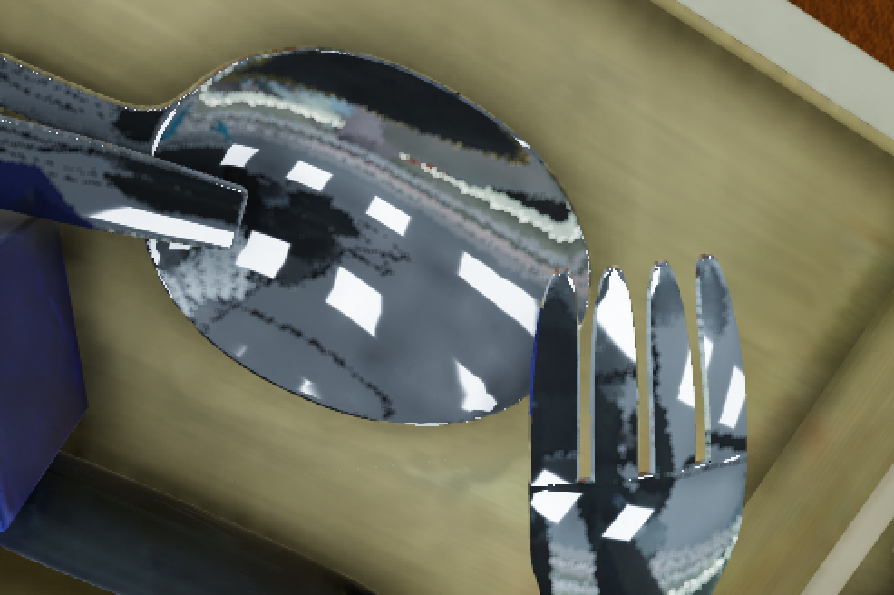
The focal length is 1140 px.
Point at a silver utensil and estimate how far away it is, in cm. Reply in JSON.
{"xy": [86, 173], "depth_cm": 17.6}
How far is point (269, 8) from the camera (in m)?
0.19
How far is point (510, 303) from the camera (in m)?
0.20
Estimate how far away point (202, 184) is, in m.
0.18
